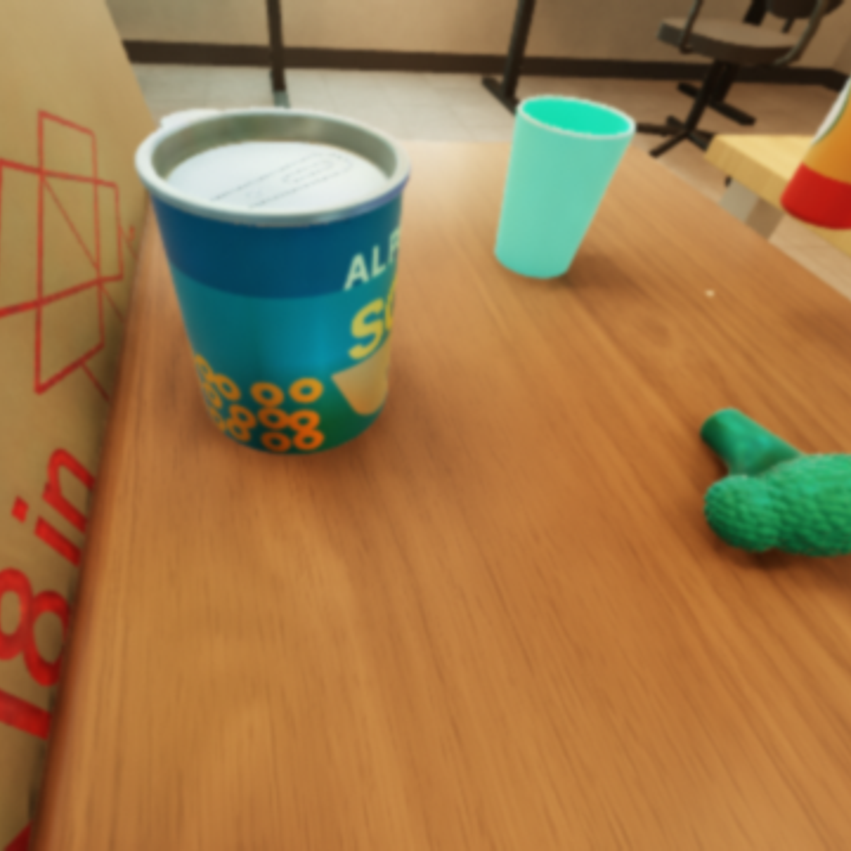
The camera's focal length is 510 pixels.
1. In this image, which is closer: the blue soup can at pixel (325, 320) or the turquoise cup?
blue soup can
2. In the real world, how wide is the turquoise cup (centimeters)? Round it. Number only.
4
